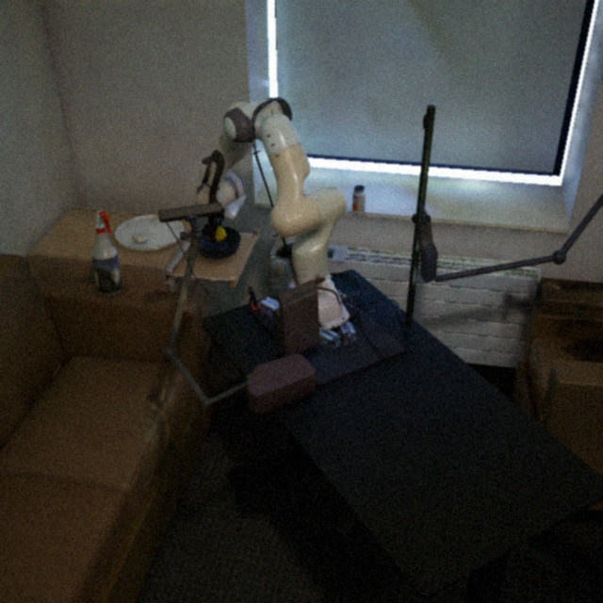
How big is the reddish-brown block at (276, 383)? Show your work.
Physical size ~ 20.8 cm
Endpoints: (248, 394), (315, 369)
Size in the image = sqrt((315 - 248)**2 + (394 - 369)**2) = 72 px
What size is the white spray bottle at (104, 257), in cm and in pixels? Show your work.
Physical size ~ 22.6 cm
Endpoints: (101, 233), (111, 294)
Size in the image = sqrt((111 - 101)**2 + (294 - 233)**2) = 62 px
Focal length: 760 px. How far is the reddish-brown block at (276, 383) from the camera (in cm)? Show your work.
Distance from the camera = focal length * physical size / size in the image = 760 * 20.8 / 72 = 219.6 cm
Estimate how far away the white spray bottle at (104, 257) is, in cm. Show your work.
Distance from the camera = focal length * physical size / size in the image = 760 * 22.6 / 62 = 277.0 cm
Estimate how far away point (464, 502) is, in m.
1.881
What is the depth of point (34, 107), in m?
2.870
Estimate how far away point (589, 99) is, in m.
2.778
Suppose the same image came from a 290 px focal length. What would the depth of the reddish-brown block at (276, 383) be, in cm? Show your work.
Distance from the camera = focal length * physical size / size in the image = 290 * 20.8 / 72 = 83.8 cm
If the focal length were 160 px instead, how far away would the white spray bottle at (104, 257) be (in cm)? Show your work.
Distance from the camera = focal length * physical size / size in the image = 160 * 22.6 / 62 = 58.3 cm
